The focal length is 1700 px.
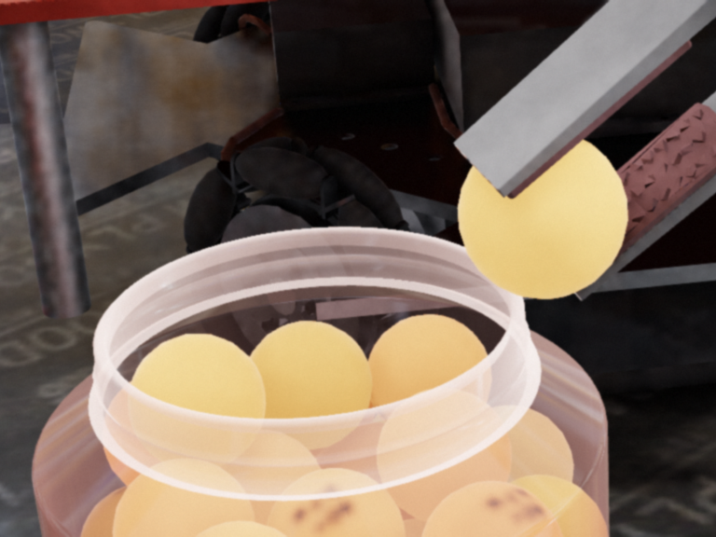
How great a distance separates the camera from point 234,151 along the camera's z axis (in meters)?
0.859

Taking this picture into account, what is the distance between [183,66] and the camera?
98.6cm

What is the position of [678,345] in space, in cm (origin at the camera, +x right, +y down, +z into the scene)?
(16.4, 3.9, 87.0)

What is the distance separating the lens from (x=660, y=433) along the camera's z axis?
2.687ft

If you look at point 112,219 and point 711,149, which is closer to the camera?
point 711,149

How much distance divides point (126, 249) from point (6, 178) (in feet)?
0.547

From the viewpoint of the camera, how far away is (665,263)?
70.3 centimetres

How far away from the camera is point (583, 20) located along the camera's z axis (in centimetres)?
83.1

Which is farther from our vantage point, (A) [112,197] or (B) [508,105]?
(A) [112,197]

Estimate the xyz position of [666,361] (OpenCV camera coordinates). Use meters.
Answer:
(0.155, 0.047, 0.856)

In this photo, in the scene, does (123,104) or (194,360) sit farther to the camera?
(123,104)

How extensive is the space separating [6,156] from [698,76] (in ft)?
1.870

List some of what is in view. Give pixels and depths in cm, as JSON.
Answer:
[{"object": "ball", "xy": [577, 197], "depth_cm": 38.4}]

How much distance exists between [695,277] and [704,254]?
0.039 ft

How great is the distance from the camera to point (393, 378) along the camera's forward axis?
52.6cm

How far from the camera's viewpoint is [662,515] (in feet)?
2.483

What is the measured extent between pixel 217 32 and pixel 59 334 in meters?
0.225

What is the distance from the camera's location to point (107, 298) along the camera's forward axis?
0.999m
